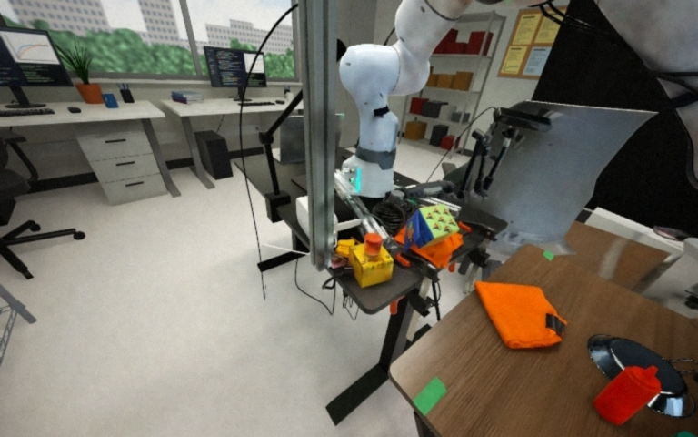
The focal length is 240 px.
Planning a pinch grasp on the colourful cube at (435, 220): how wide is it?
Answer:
11.5 cm.
